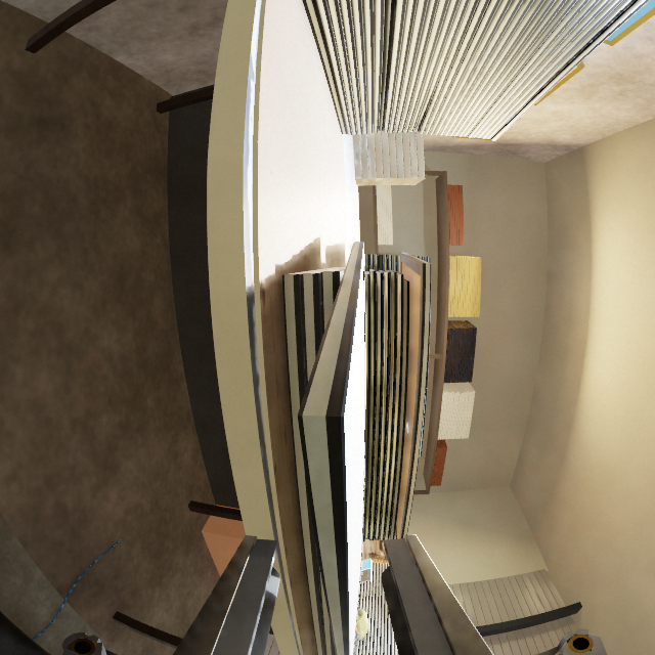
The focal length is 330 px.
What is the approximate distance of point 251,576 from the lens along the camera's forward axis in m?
0.077

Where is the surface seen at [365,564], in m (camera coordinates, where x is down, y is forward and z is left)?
(0.620, 0.715, -0.100)

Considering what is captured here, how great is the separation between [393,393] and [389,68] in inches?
21.28

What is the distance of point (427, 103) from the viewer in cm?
49.0

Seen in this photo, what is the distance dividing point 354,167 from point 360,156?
59mm

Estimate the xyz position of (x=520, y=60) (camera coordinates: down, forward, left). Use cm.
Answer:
(-36.5, 29.6, -26.4)

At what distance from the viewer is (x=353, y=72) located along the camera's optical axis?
378 millimetres

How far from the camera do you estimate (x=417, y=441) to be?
471 mm

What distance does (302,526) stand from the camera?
23.4 centimetres

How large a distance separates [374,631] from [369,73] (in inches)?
56.67

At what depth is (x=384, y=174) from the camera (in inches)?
52.44

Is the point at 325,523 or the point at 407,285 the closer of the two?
the point at 325,523

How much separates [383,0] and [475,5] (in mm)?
103

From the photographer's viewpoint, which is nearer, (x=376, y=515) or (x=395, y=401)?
(x=395, y=401)

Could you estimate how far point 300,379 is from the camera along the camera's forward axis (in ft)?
0.684

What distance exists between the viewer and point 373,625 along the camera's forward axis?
2.616 ft

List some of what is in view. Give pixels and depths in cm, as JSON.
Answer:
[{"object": "framed panel", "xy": [331, 509], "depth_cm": 9.0}]

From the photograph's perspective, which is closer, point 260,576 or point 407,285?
point 260,576
